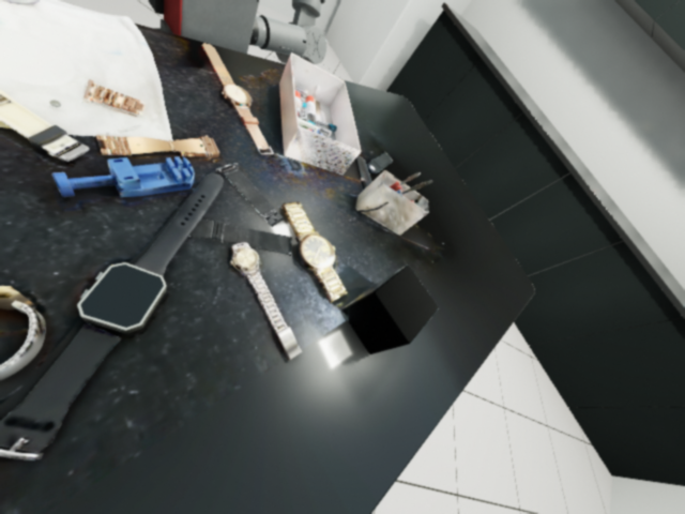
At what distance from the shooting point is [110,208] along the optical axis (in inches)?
8.96

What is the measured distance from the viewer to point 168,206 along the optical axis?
0.835 feet

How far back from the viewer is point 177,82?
0.328 meters

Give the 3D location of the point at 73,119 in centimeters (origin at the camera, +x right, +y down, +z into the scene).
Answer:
(-24.8, -12.7, 24.1)

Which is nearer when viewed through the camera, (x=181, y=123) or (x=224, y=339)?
(x=224, y=339)

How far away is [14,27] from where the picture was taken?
0.250m

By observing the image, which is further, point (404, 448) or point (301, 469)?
point (404, 448)

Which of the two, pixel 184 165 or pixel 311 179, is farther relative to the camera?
pixel 311 179

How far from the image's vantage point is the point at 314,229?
339 mm

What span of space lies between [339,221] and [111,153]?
9.93 inches

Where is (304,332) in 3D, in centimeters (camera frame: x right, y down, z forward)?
(-3.9, 7.8, 27.0)

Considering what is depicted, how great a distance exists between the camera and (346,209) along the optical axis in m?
0.390

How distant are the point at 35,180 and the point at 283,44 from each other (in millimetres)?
459

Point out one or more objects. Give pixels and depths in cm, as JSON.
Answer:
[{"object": "black box", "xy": [406, 298], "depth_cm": 27.8}, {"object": "blue link remover", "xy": [149, 181], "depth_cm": 24.6}, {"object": "rose gold watch band", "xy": [209, 149], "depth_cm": 29.7}, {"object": "white cloth", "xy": [119, 54], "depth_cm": 29.8}, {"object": "black smartwatch", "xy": [133, 298], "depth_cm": 19.6}]

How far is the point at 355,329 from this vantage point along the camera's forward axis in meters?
0.298

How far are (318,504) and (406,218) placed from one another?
33.9 centimetres

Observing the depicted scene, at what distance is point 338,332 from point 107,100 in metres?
0.336

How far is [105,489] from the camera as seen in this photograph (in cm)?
15.9
